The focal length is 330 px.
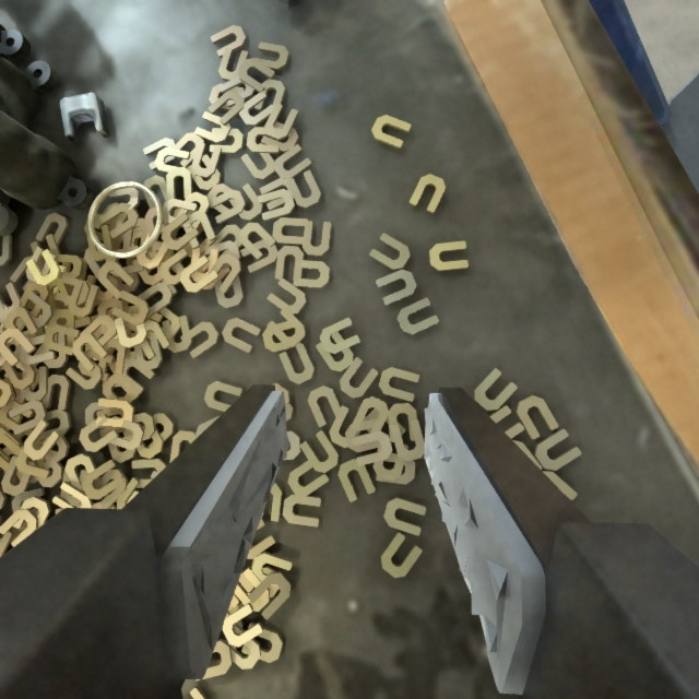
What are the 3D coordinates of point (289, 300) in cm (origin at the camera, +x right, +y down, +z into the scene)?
(-2.0, -1.6, 11.2)

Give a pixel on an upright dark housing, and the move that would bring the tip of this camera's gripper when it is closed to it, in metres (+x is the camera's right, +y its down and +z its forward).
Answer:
(37, 179), offset (-0.106, -0.072, 0.044)

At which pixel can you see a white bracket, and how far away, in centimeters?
(95,107), 12.0 centimeters

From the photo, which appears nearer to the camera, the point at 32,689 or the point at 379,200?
the point at 32,689

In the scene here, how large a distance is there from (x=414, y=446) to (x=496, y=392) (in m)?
0.031

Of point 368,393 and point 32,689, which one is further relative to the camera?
point 368,393

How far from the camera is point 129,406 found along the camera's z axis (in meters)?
0.109

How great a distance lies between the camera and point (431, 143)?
112 millimetres

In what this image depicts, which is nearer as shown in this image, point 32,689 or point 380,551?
point 32,689

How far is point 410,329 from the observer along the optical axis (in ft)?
0.347

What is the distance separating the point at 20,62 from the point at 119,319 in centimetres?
11.4

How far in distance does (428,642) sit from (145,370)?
123mm

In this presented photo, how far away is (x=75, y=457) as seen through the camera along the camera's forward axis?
0.109 meters

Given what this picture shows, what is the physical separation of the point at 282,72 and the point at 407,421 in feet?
0.425

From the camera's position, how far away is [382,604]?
102 mm

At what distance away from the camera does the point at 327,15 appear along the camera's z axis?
11.9 cm

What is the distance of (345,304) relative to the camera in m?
0.110

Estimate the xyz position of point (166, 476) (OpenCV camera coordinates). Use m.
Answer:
(-0.021, 0.015, 0.038)

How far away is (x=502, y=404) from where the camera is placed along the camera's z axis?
0.103 m
